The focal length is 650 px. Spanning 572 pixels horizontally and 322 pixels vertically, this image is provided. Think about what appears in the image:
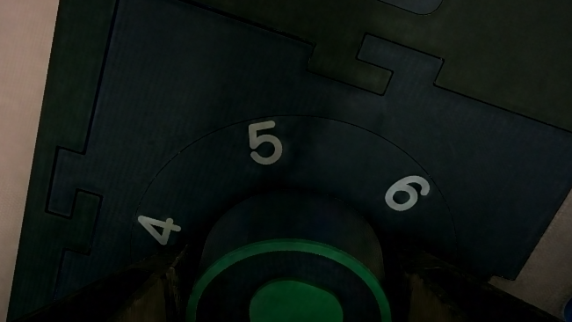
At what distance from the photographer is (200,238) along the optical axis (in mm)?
146

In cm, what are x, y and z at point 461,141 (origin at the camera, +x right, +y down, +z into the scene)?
(3.6, -0.4, 13.3)

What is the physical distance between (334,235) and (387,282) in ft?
0.085

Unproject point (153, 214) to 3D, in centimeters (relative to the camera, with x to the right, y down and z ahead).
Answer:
(-2.9, 1.2, 14.3)

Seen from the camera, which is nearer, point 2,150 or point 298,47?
point 298,47

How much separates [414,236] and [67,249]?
0.258 feet

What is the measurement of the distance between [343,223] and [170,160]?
3.9 centimetres

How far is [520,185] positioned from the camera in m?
0.137

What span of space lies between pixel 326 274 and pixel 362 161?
0.085 ft

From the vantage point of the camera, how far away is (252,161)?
137 millimetres

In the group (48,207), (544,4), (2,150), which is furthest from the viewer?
(2,150)

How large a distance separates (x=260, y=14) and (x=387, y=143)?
0.121ft

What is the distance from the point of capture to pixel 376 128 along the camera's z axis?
0.434 ft

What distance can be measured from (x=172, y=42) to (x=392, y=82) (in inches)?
1.72

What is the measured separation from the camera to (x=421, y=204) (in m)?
0.140

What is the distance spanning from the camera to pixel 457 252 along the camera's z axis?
5.73 inches

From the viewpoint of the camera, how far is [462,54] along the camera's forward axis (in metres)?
0.125

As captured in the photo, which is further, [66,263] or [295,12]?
[66,263]

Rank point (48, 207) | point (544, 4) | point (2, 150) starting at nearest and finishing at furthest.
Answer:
1. point (544, 4)
2. point (48, 207)
3. point (2, 150)

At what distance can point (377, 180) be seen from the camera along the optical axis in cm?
13.8

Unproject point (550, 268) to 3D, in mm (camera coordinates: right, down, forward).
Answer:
(61, 25, 147)

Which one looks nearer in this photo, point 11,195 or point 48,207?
point 48,207

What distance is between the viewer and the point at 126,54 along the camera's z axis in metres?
0.127
